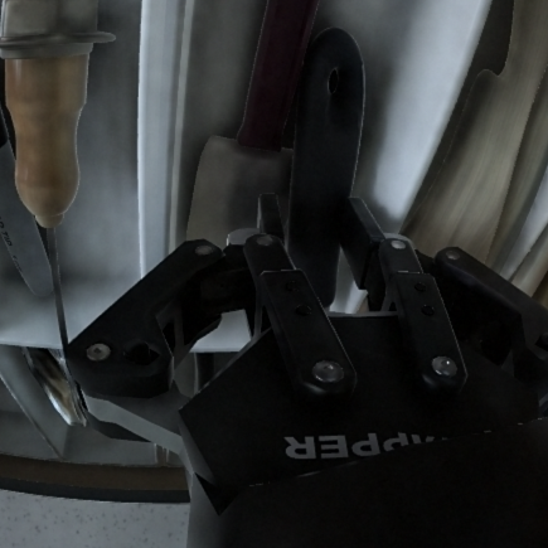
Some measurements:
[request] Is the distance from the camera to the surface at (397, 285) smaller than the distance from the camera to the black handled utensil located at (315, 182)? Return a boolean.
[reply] True
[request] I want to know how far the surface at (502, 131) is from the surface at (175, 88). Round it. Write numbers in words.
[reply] Thirteen centimetres.
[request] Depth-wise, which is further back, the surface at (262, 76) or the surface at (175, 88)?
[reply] The surface at (262, 76).
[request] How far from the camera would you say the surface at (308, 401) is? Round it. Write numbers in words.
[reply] Eight centimetres.
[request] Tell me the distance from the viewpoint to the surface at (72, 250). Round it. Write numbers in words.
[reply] Nineteen centimetres.
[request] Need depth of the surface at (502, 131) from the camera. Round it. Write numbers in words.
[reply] Fifteen centimetres.
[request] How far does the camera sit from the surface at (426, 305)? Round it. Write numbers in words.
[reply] Ten centimetres.
